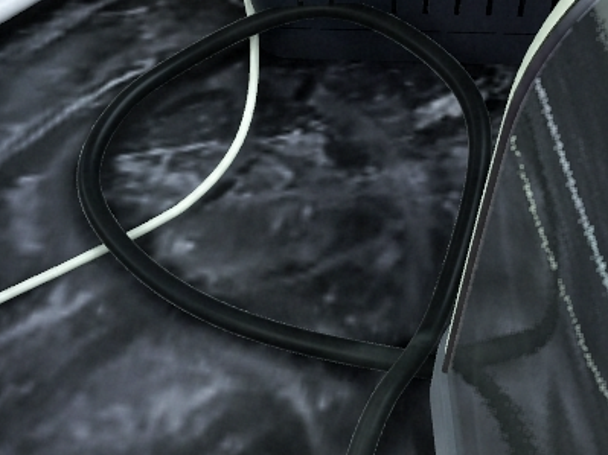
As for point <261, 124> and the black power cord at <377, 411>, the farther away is point <261, 124>.
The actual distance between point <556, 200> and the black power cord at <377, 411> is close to 11.6 centimeters.
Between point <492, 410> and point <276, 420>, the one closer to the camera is point <492, 410>.
